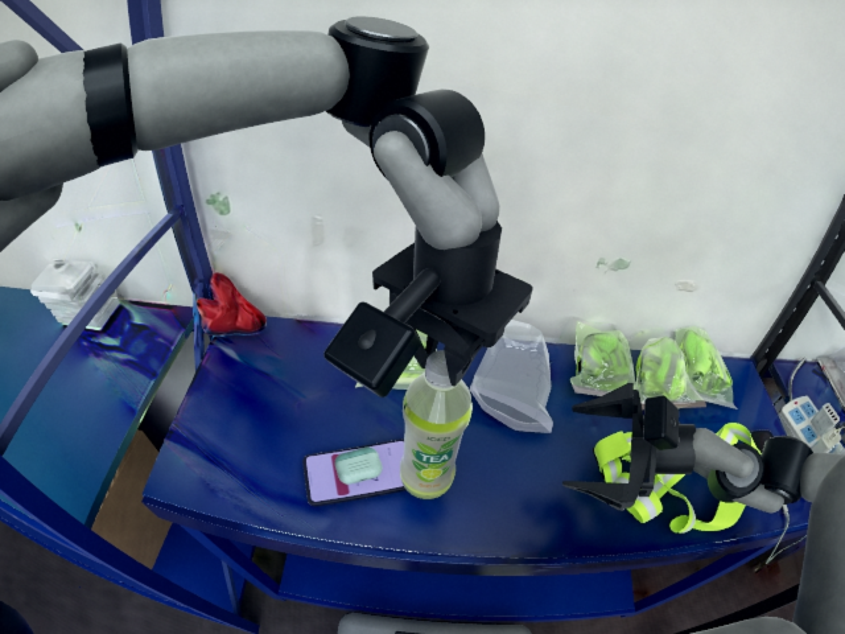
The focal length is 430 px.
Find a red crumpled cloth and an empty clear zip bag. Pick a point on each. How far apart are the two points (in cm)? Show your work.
Red crumpled cloth: pixel (225, 318), depth ≈ 70.8 cm
Empty clear zip bag: pixel (497, 386), depth ≈ 65.1 cm
Gap across the image ≈ 47.4 cm
Depth gap = 70.8 - 65.1 = 5.7 cm
Total distance = sqrt(gap across the image^2 + depth gap^2) = sqrt(47.4^2 + 5.7^2) = 47.7 cm
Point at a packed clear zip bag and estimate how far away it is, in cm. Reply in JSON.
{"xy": [613, 367], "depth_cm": 65.3}
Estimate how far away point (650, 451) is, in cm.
39.2
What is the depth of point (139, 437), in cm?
90.5
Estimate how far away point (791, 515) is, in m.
0.483
